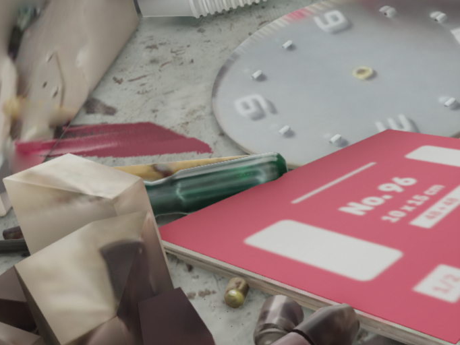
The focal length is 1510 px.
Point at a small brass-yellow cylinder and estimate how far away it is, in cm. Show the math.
Pixel: (235, 286)
Endpoints: (230, 307), (242, 278)
Span in the image = sqrt((242 - 230)**2 + (307 - 278)**2) = 31 px
True span ~ 1.7 cm
Distance from the camera = focal length * true span / span in the image = 1510 * 1.7 / 31 = 82.8 cm
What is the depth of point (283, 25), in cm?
101.1
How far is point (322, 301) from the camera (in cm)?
77.2
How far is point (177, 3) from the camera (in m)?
1.033
